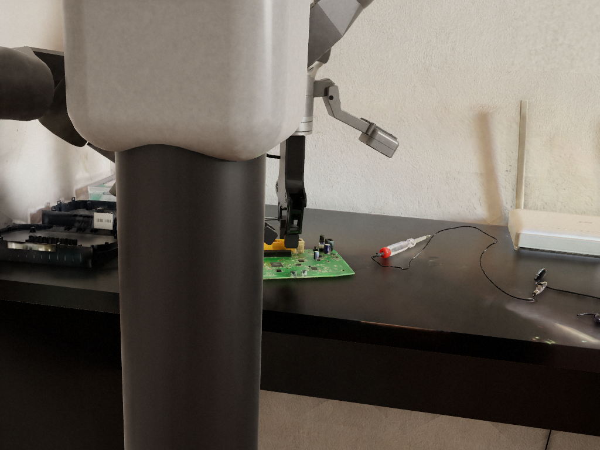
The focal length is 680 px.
is point column 75, row 370 nearer to camera compared to the white router at column 538, row 232
Write 1 for yes and 0 for no.

0

For this image, is the camera closer to the clear tester screwdriver at column 386, row 250 or not, when compared with point column 166, row 42? Write 1 for yes and 0 for no.

0

how far is it the clip wire at column 541, row 287 to the black plain router case at column 29, row 241
(Unit: centimetres) A rough figure will do.

64

How far is the white router at column 538, row 232 from the clear tester screwdriver at column 386, row 250 in centimetres? A rough figure will do.

22

